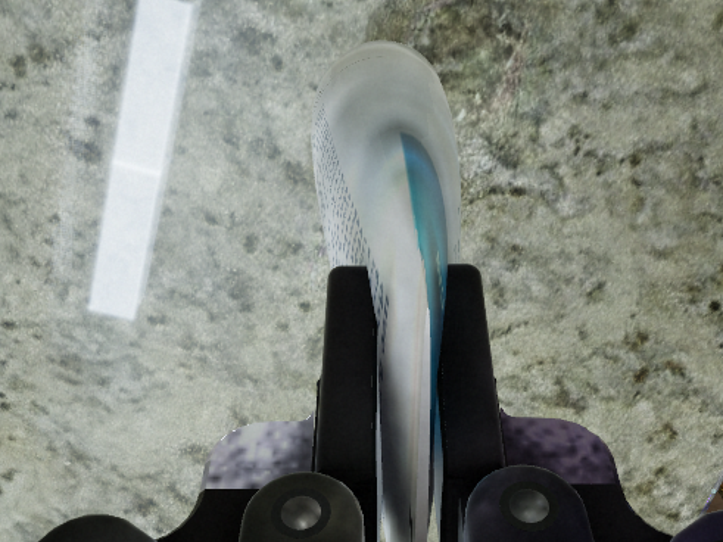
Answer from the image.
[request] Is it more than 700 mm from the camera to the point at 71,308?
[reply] Nope
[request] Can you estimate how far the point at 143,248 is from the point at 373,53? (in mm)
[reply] 136 mm
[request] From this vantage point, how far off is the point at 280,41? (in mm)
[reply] 286 mm
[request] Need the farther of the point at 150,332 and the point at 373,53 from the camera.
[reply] The point at 150,332
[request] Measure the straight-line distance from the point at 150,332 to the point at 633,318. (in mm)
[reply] 185 mm
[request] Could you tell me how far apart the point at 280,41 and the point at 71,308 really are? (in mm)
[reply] 130 mm
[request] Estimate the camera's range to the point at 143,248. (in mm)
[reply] 318 mm
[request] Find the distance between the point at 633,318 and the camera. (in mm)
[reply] 326 mm
